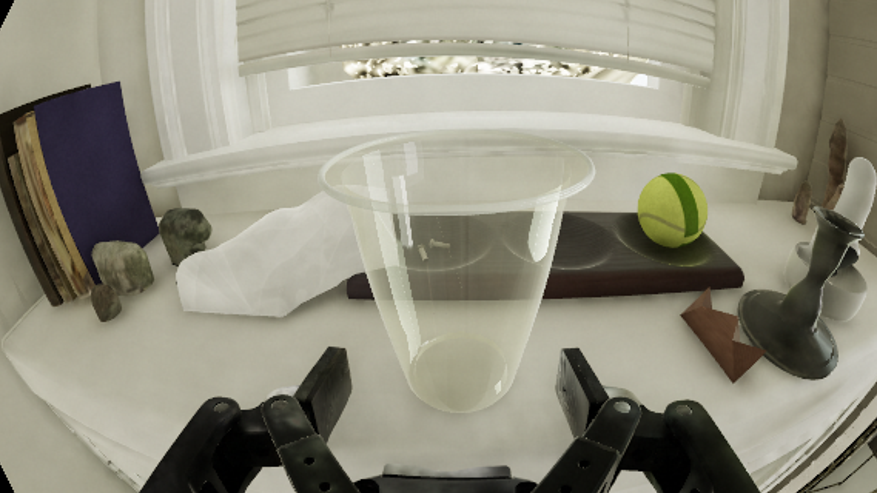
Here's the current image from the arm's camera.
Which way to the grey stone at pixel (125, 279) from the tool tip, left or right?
Hmm, left.
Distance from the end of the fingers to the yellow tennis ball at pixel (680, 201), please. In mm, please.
The yellow tennis ball at pixel (680, 201) is 213 millimeters away.
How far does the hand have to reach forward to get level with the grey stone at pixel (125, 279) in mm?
Roughly 68 millimeters ahead of the tips.
